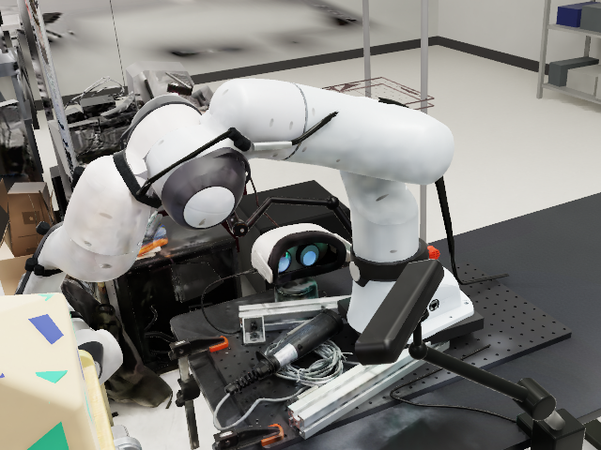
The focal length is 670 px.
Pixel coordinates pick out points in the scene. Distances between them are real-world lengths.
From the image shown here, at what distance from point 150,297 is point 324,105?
1498 mm

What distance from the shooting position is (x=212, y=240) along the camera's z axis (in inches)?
88.75

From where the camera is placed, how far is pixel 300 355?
1151mm

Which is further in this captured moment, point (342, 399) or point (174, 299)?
point (174, 299)

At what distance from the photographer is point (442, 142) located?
953mm

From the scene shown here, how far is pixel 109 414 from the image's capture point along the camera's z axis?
1496 millimetres

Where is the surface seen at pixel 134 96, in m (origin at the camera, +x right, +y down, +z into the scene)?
(-0.560, -0.437, 2.248)

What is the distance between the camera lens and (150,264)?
84.24 inches

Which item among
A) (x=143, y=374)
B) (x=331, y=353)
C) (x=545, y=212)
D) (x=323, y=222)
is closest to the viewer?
(x=331, y=353)

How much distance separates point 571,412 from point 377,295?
345 millimetres

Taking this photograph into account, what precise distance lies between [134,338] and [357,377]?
1.30m

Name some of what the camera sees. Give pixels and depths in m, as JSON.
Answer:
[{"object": "white rounded housing", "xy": [287, 263], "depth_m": 1.338}, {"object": "grey cable", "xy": [331, 348], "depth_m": 1.163}]

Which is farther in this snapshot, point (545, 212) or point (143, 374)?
point (143, 374)

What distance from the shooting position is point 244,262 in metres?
2.83

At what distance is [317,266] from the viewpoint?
53.23 inches

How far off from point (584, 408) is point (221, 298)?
1515 mm

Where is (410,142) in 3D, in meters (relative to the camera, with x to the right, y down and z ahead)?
(0.155, -0.116, 0.944)

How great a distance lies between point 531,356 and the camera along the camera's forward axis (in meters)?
1.17
